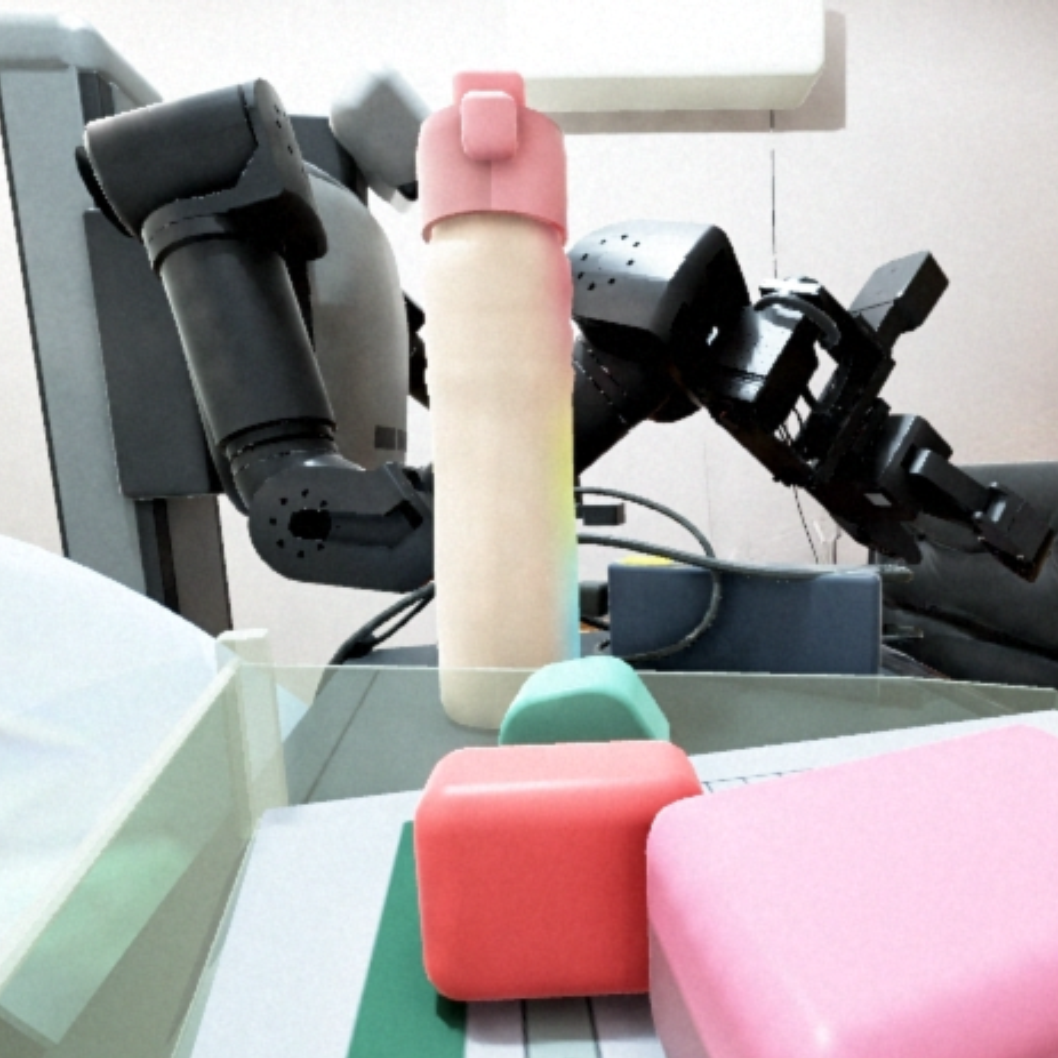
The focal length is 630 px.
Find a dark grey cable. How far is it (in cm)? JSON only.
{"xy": [622, 540], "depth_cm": 31.3}
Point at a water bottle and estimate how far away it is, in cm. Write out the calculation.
Position in the image: (524, 419)
Endpoints: (432, 443), (573, 439)
Size in the image = sqrt((573 - 432)^2 + (443 - 439)^2) = 141 px
Physical size ≈ 5.8 cm
Distance from the camera = focal length * physical size / size in the image = 630 * 5.8 / 141 = 25.9 cm
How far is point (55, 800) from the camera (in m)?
0.164
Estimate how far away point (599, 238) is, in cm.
40.0
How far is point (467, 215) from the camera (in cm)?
24.4
